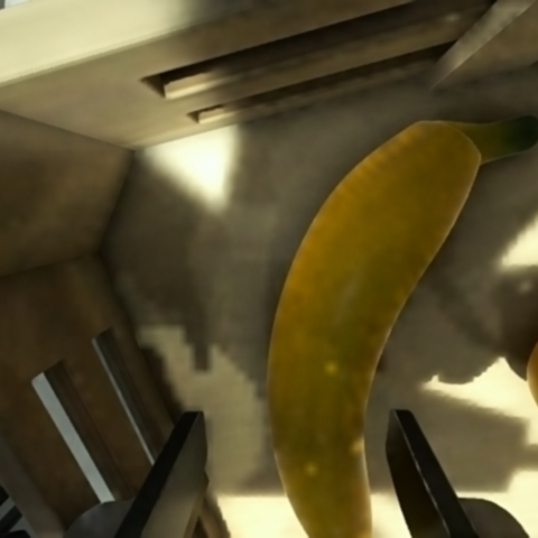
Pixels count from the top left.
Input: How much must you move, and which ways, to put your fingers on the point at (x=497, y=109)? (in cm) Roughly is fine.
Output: right by 6 centimeters; up by 11 centimeters; forward by 1 centimeter
